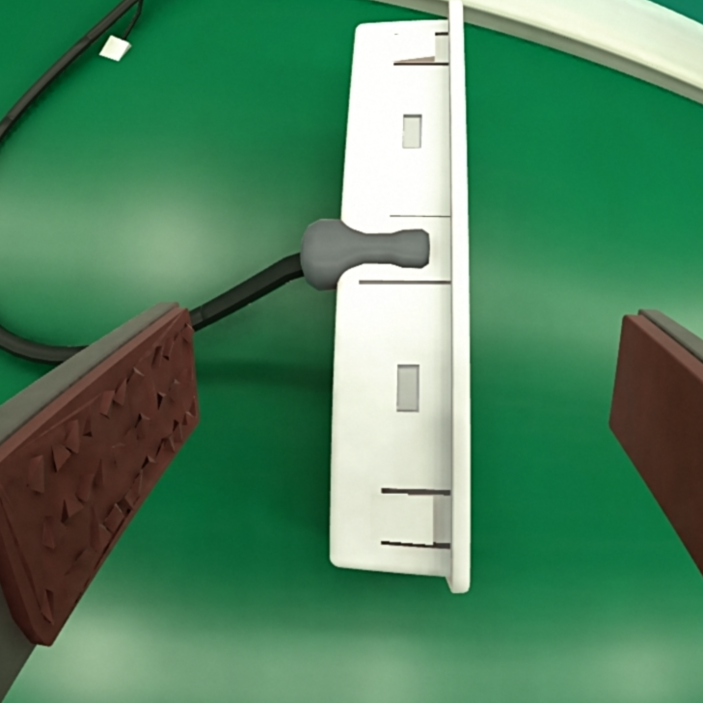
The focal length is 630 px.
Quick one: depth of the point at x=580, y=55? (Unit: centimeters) 22.0 centimeters
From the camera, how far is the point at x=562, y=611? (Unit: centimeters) 17.0 centimeters
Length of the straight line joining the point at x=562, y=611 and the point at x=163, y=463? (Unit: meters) 0.137 meters
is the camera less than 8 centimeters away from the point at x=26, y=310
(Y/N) N
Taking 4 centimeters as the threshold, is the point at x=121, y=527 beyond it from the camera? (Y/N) Y
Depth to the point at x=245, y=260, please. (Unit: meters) 0.180 meters
